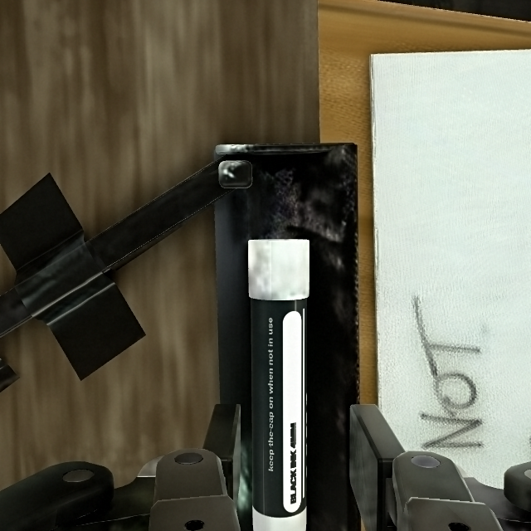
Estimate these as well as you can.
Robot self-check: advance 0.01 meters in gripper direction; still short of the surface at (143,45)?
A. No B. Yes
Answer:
B
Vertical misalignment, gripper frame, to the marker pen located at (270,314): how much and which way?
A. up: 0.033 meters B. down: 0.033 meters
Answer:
A
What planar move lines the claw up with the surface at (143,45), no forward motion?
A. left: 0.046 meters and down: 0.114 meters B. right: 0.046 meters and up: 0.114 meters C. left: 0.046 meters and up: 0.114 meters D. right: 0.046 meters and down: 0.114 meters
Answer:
C
